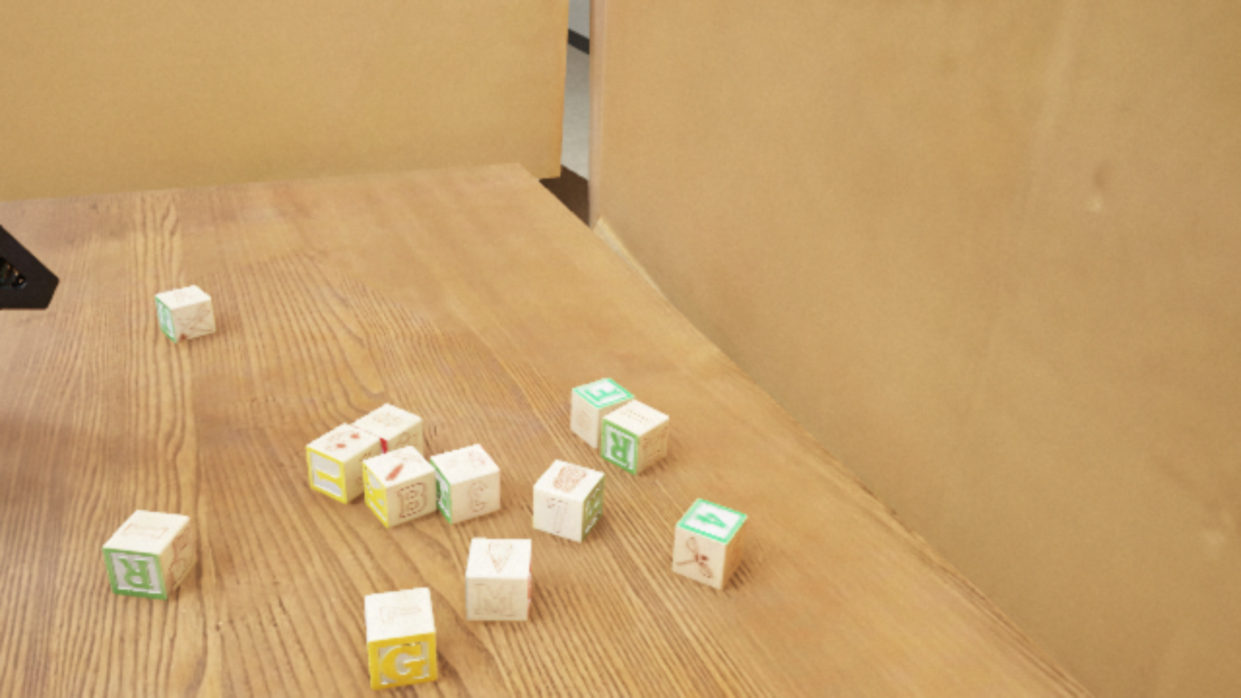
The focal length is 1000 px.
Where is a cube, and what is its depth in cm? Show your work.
Position in the image: (635, 427)
Endpoints: (601, 420), (666, 453)
Size in pixels = sqrt((666 - 601)**2 + (453 - 420)**2) = 73 px
Physical size ~ 4.8 cm
Depth = focal length * physical size / size in pixels = 1000 * 4.8 / 73 = 65.8 cm
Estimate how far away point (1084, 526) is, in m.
0.466
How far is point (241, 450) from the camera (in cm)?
61.3
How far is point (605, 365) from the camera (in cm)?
73.4
